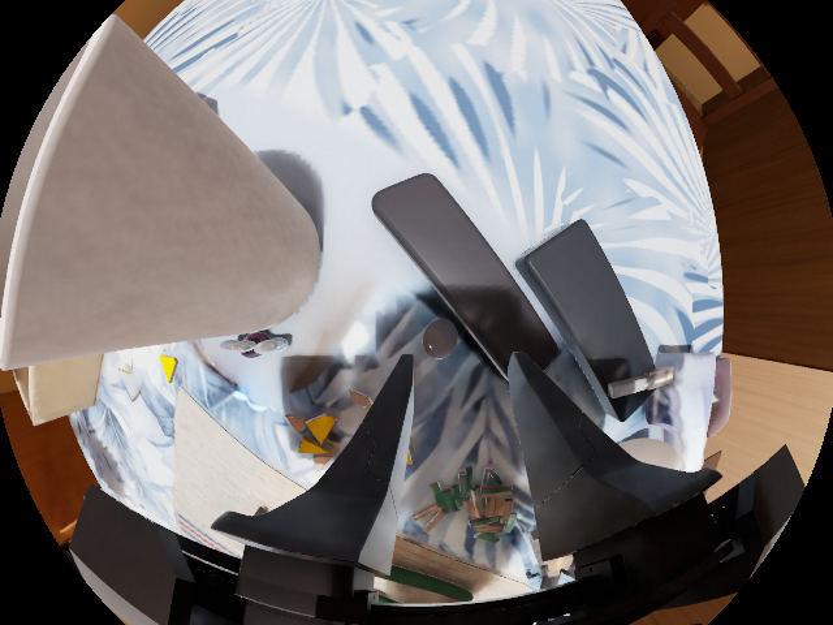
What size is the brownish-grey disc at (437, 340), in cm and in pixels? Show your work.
True size: about 2.1 cm
Opposite edges: (425, 352), (454, 324)
Size in pixels = sqrt((454 - 425)^2 + (352 - 324)^2) = 40 px
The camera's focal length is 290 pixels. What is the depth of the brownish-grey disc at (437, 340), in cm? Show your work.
Distance from the camera = focal length * true size / size in pixels = 290 * 2.1 / 40 = 15.2 cm
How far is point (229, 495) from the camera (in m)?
0.162
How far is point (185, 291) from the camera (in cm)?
6.2
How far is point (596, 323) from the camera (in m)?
0.142
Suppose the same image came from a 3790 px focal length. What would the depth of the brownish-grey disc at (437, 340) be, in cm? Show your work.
Distance from the camera = focal length * true size / size in pixels = 3790 * 2.1 / 40 = 199.0 cm
